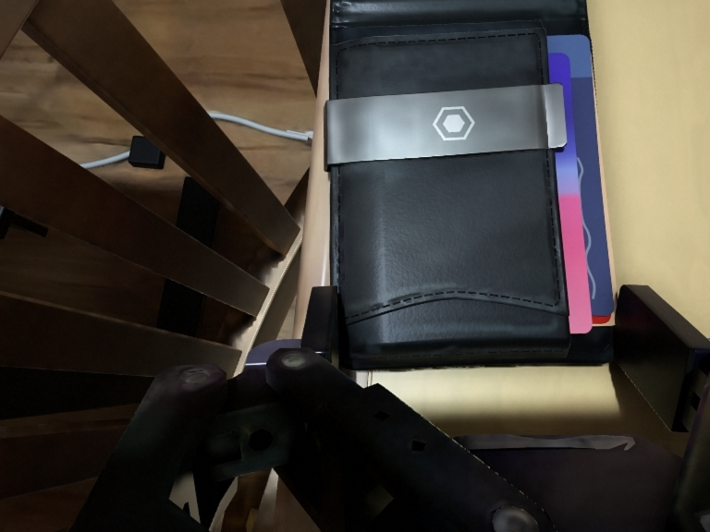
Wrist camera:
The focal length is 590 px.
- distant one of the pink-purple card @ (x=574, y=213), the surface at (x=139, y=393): The surface at (x=139, y=393).
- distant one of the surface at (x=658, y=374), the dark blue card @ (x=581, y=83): The dark blue card @ (x=581, y=83).
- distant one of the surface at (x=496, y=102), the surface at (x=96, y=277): The surface at (x=96, y=277).
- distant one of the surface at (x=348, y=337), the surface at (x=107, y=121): The surface at (x=107, y=121).
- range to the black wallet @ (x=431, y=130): 6.7 inches.
